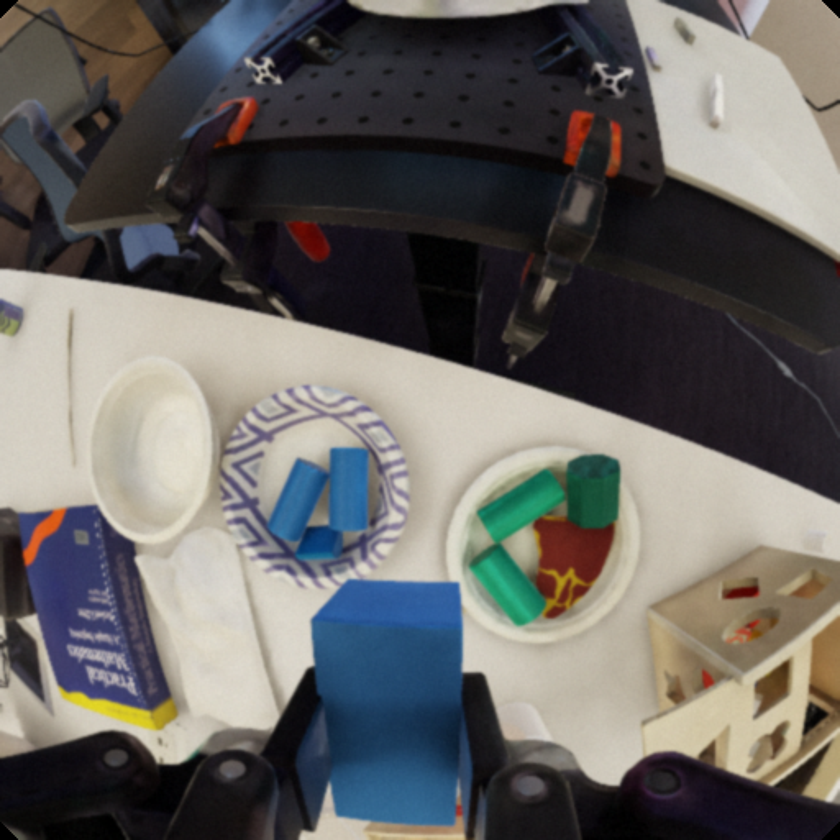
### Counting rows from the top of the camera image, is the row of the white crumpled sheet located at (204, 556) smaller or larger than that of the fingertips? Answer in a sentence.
The row number is smaller for the white crumpled sheet located at (204, 556).

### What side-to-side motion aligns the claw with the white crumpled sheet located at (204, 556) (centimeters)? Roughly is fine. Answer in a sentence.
To line the gripper up with the white crumpled sheet located at (204, 556), it needs to move 19 centimeters to the left.

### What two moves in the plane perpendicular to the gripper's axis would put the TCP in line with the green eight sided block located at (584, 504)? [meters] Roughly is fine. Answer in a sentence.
To center the green eight sided block located at (584, 504) on the tool axis, the gripper moves 0.12 meters to the right and 0.03 meters up.

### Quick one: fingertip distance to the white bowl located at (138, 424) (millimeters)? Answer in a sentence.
The white bowl located at (138, 424) sits 362 millimeters from the gripper's fingertips.

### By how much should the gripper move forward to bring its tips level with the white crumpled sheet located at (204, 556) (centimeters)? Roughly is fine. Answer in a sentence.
Counting only the direction the gripper points, the white crumpled sheet located at (204, 556) is ahead of the jaw tips by 23 centimeters.

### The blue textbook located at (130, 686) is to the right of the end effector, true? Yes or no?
No.

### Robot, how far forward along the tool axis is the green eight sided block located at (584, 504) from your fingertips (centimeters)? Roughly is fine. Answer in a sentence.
Only counting the approach direction, the green eight sided block located at (584, 504) is forward of the fingertip plane by 17 centimeters.

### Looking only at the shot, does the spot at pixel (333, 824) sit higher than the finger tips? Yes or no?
No.

